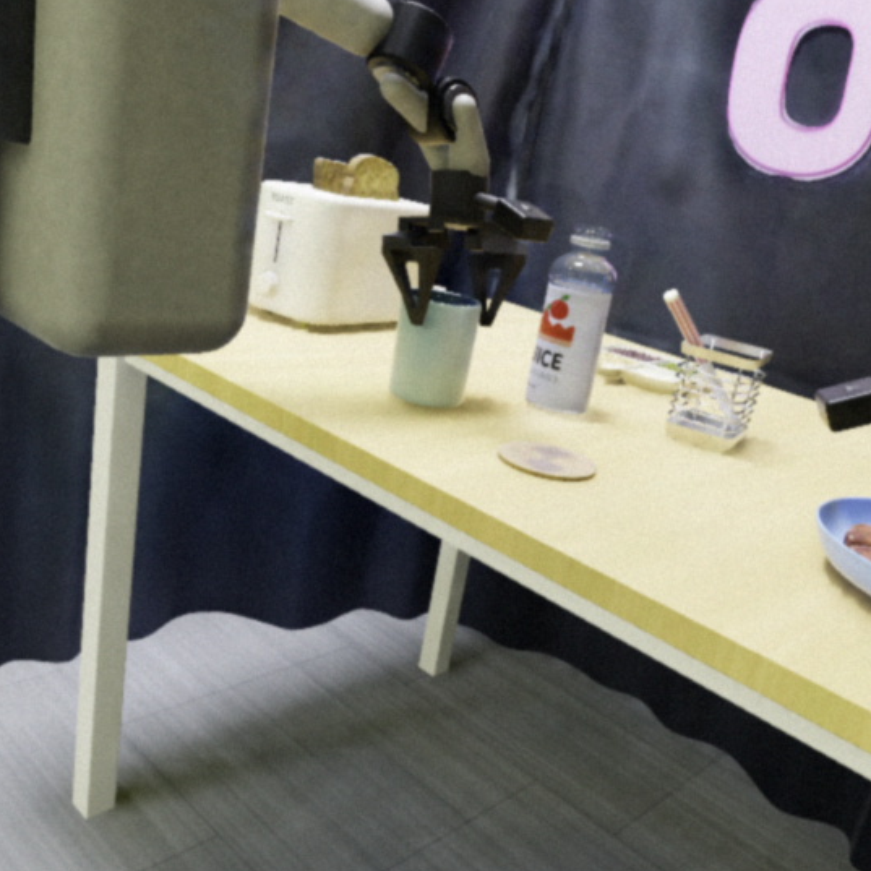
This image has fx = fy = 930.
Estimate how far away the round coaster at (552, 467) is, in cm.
81.7
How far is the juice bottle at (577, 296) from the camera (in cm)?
95.4
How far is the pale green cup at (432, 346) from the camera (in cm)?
93.0
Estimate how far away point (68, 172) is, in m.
0.340
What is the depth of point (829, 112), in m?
1.408
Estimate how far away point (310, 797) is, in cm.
142.8
